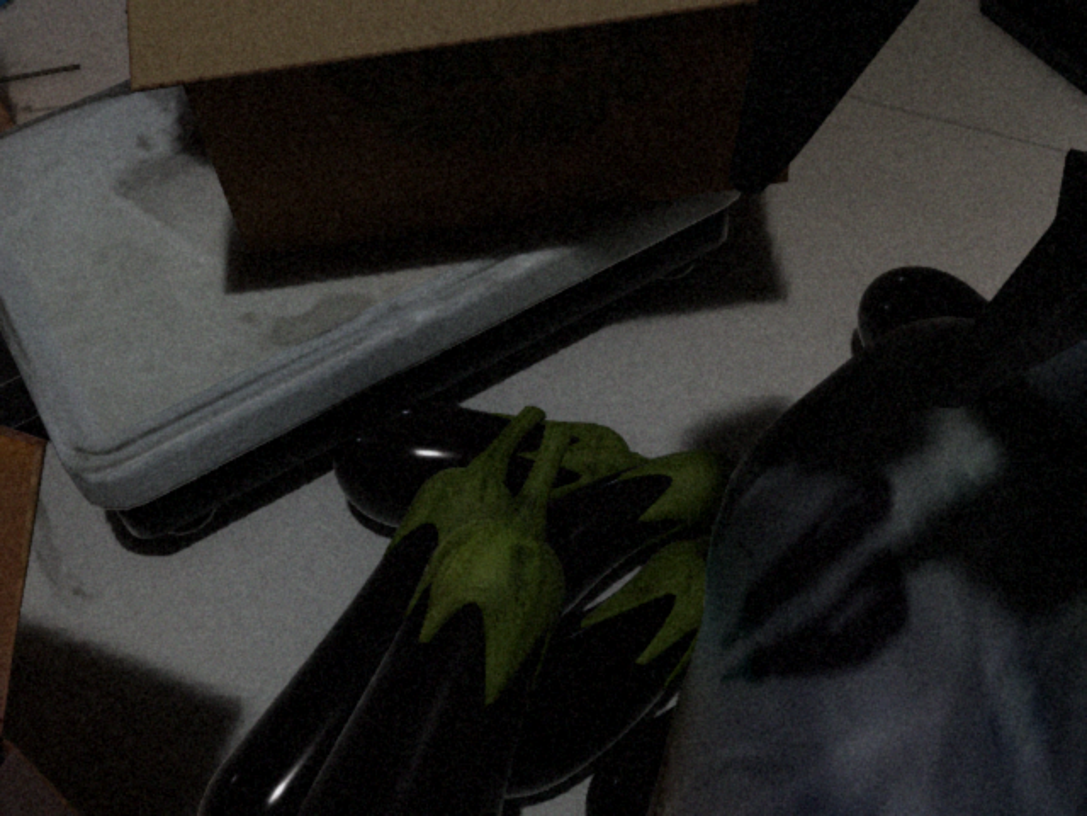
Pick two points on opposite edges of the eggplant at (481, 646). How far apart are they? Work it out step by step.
Physical span ≈ 5.8 cm
Edges: (407, 609), (538, 676)
Apparent span = √((538 − 407)² + (676 − 609)²) = 147 px
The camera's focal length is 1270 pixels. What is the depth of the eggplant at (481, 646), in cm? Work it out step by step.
Depth = focal length × physical span ÷ apparent span = 1270 × 5.8 ÷ 147 = 50.1 cm
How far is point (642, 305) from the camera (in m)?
0.755
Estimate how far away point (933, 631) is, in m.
0.395
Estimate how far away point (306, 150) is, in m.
0.628
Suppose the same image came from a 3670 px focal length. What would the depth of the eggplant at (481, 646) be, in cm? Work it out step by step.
Depth = focal length × physical span ÷ apparent span = 3670 × 5.8 ÷ 147 = 144.8 cm
